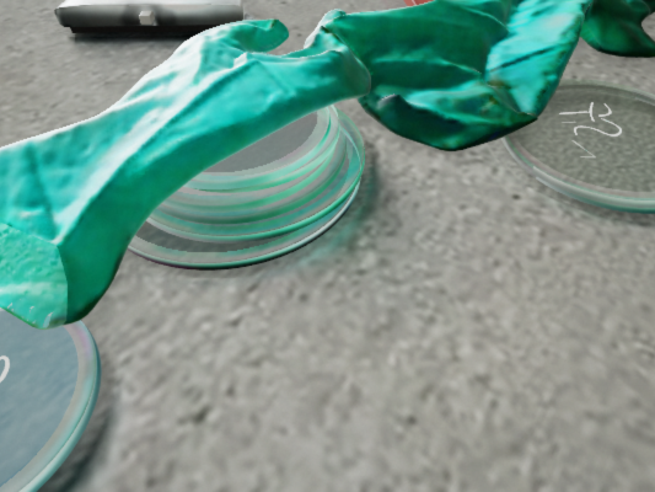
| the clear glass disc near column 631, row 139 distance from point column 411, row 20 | 15.2 centimeters. |
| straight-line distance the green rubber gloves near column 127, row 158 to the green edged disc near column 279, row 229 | 7.3 centimeters. |
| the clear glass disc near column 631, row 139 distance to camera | 26.9 centimeters. |
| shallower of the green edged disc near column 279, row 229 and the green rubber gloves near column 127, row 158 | The green rubber gloves. |
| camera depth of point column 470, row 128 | 27.0 centimeters. |
